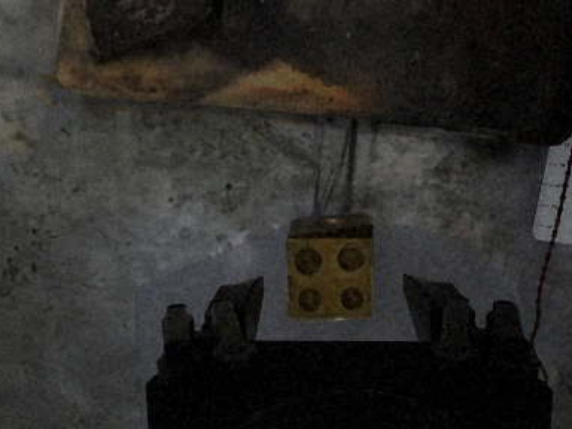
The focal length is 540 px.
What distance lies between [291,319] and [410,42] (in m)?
0.129

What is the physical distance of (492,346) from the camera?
16.4cm

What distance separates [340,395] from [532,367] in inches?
1.93

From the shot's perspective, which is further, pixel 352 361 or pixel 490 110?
pixel 490 110

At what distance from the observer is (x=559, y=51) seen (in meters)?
0.225

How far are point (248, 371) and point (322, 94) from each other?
13.9cm

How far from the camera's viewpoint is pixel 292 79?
228 mm

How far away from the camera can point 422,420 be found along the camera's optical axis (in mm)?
92

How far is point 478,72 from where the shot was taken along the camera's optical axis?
226 mm

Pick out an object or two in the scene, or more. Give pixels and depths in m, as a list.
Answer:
- brass dapping block (315, 295): 0.238 m

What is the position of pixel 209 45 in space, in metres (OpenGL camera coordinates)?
(-0.032, 0.070, -0.227)

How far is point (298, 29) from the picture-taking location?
0.738 ft

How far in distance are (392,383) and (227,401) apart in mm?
38

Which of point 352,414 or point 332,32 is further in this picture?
point 332,32

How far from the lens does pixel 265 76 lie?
22.8 centimetres

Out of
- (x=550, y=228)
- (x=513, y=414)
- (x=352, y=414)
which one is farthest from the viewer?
(x=550, y=228)

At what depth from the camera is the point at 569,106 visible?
22.7 centimetres

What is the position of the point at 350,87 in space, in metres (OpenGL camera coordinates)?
(0.027, 0.054, -0.228)
